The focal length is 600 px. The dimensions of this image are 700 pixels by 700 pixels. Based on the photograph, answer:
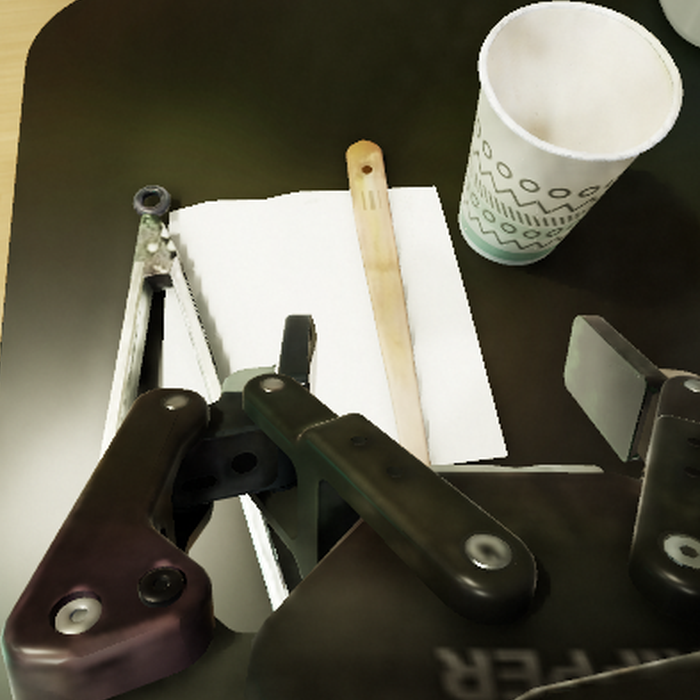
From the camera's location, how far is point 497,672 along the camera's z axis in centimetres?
7.2

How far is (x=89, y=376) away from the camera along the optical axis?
31.5cm

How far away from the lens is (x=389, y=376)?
0.309 meters

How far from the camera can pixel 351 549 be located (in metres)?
0.087

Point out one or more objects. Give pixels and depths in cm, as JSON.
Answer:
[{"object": "wooden spoon", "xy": [371, 157], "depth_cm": 36.3}, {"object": "white patterned paper cup", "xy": [540, 98], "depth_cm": 31.2}]

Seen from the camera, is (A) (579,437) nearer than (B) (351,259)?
Yes

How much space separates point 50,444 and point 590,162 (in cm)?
28.3

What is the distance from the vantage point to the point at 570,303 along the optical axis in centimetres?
33.7

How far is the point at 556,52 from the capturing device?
0.288 m

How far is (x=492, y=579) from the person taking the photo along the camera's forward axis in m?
0.074

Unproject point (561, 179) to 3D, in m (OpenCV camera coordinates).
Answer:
(0.090, -0.075, 0.254)

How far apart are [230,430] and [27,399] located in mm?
241

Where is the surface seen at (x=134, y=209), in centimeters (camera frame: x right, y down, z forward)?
(-13.2, -8.8, 35.4)

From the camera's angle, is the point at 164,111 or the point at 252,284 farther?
the point at 164,111

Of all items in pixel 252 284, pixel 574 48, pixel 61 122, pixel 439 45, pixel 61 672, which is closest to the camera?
pixel 61 672

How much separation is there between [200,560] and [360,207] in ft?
0.675

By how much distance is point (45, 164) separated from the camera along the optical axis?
0.365 m

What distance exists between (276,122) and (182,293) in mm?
146
